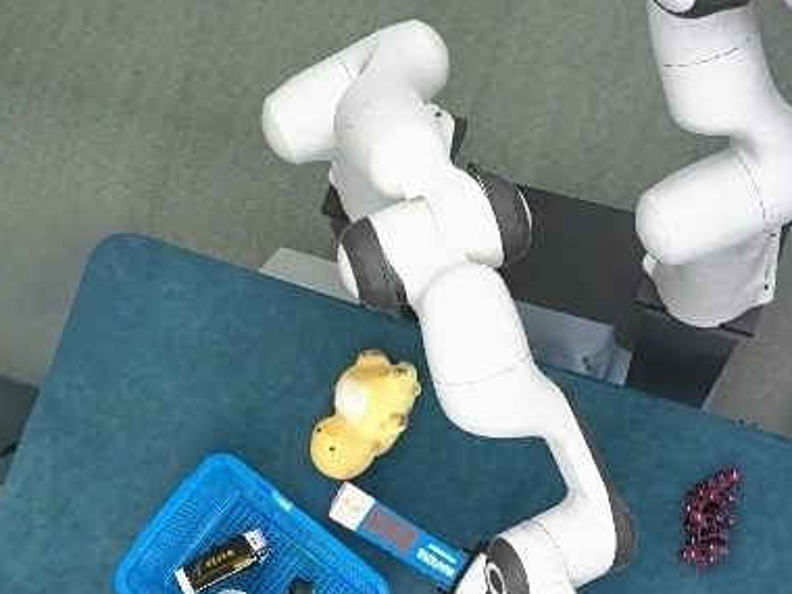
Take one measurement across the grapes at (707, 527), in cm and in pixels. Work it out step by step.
True size: about 12.9 cm
Edges: (704, 568), (712, 477)
Apparent size = sqrt((712 - 704)^2 + (568 - 477)^2) = 91 px
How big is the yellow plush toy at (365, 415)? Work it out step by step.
True size: about 18.7 cm
Edges: (336, 479), (390, 364)
Apparent size = sqrt((390 - 336)^2 + (479 - 364)^2) = 127 px
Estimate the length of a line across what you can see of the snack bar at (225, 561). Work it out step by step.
True size: about 14.6 cm
Edges: (181, 586), (266, 539)
Apparent size = sqrt((266 - 181)^2 + (586 - 539)^2) = 97 px
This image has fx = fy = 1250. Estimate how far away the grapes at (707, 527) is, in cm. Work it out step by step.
Distance from the camera = focal length * true size / apparent size = 1250 * 12.9 / 91 = 177.2 cm
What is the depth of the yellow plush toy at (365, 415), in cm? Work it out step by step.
Distance from the camera = focal length * true size / apparent size = 1250 * 18.7 / 127 = 184.1 cm
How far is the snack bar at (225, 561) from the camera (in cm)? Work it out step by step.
Distance from the camera = focal length * true size / apparent size = 1250 * 14.6 / 97 = 188.1 cm
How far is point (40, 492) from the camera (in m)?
1.996
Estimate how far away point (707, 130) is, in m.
1.414
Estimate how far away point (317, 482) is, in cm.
190.1
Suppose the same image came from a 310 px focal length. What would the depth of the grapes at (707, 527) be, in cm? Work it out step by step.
Distance from the camera = focal length * true size / apparent size = 310 * 12.9 / 91 = 43.9 cm
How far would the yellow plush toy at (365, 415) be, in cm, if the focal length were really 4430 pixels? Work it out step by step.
Distance from the camera = focal length * true size / apparent size = 4430 * 18.7 / 127 = 652.3 cm
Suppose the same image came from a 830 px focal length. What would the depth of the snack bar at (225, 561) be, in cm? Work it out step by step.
Distance from the camera = focal length * true size / apparent size = 830 * 14.6 / 97 = 124.9 cm
